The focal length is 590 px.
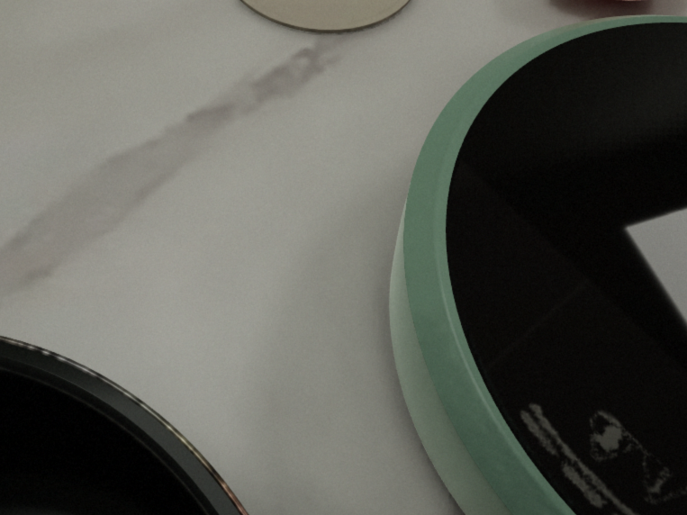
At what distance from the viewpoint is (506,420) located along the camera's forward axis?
174 millimetres

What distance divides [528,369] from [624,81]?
136 mm

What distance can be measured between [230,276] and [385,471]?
4.21 inches

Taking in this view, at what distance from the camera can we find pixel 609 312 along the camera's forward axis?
19.3 centimetres

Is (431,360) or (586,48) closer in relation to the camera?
(431,360)

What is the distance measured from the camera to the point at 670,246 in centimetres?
20.7

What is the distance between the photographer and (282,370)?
24.8cm

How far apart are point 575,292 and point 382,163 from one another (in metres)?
0.135

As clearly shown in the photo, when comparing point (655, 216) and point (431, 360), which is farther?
point (655, 216)

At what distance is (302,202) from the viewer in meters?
0.288

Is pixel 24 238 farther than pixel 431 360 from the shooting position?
Yes

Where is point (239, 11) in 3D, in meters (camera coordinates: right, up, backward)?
(-0.061, 0.144, -0.345)

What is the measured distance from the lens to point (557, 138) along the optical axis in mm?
226

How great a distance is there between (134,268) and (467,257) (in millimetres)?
151

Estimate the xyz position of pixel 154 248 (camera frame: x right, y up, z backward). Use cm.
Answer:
(-8.7, 0.4, -27.0)

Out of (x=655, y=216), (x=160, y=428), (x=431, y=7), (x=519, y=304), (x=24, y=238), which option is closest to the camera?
(x=160, y=428)

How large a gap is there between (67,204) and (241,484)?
0.502ft

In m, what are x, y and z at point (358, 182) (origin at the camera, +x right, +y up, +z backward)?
(0.008, 0.038, -0.295)

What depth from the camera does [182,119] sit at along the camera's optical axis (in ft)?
1.002

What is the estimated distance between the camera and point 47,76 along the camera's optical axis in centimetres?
31.2

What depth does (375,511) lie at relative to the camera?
0.225 meters

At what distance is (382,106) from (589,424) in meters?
0.202

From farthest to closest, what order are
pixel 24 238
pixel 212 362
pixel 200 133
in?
pixel 200 133
pixel 24 238
pixel 212 362
